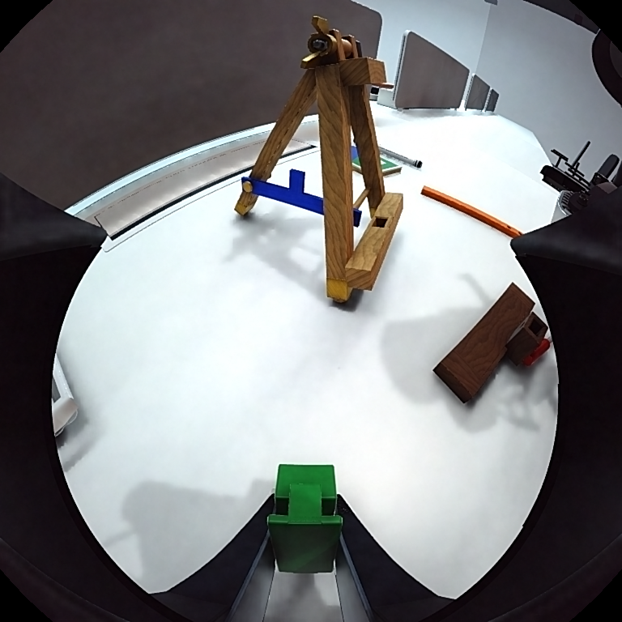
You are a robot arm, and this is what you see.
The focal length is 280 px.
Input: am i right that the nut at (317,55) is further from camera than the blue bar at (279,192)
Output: no
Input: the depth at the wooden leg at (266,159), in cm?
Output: approximately 21 cm
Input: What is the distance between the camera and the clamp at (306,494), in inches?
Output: approximately 3 in
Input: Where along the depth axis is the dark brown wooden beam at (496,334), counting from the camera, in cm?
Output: approximately 19 cm
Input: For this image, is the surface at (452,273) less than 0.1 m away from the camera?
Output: no
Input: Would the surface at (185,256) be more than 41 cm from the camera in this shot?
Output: no
